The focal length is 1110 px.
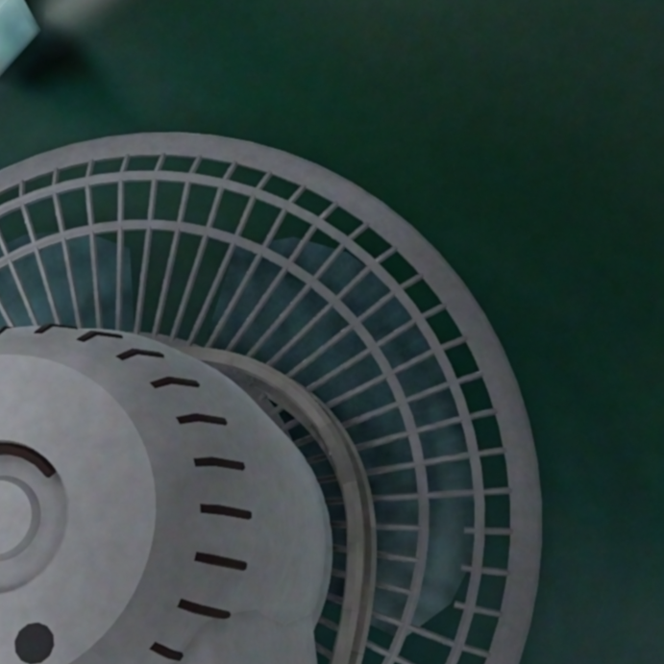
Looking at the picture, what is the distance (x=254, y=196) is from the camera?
0.310 m

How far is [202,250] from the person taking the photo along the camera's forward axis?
0.308 m

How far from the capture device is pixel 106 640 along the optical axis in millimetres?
177

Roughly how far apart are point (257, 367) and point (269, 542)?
80 millimetres

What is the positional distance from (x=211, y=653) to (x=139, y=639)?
0.053 feet

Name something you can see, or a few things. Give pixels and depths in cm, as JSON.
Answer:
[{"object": "white desk fan", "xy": [161, 560], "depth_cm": 18.0}]

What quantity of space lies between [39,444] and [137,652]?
0.123 feet

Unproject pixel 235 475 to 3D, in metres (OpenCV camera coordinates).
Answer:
(-0.017, 0.026, 0.201)

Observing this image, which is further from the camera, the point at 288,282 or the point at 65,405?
the point at 288,282

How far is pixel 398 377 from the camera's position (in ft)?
1.034

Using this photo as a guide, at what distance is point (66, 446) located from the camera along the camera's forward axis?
0.184 m

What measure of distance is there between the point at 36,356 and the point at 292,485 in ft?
0.217

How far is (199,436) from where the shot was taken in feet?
0.634

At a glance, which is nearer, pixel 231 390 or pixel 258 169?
pixel 231 390

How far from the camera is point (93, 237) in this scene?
12.36 inches

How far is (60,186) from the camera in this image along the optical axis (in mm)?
319

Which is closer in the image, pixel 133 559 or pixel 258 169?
pixel 133 559

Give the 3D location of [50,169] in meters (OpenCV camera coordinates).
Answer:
(-0.082, -0.048, 0.328)
